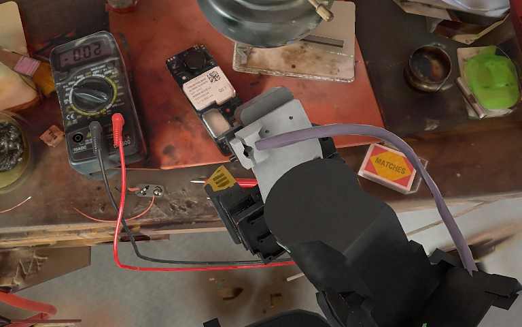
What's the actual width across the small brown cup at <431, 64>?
I'd put it at 41 mm.

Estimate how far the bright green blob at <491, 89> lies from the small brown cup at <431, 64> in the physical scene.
Around 65 mm, point to point.

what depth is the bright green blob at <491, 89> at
It's 526 mm away.

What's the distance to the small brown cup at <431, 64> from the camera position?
That's 530 mm.

